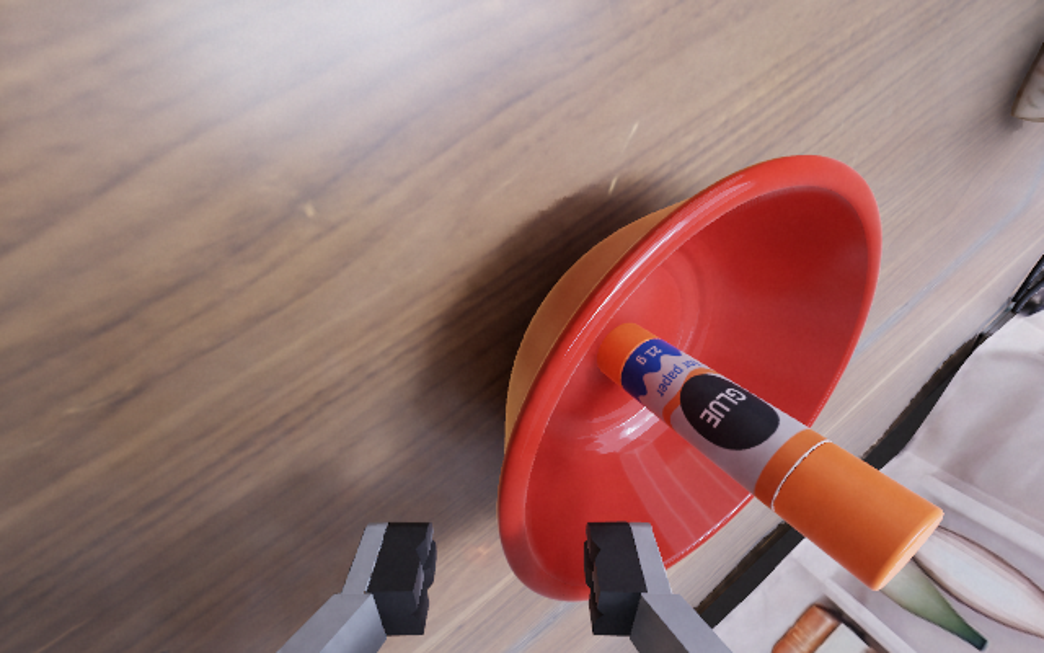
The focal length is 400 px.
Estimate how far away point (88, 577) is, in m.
0.109
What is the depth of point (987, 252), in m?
0.381
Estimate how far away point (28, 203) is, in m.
0.075
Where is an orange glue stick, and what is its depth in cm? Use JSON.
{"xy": [767, 436], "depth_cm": 11.3}
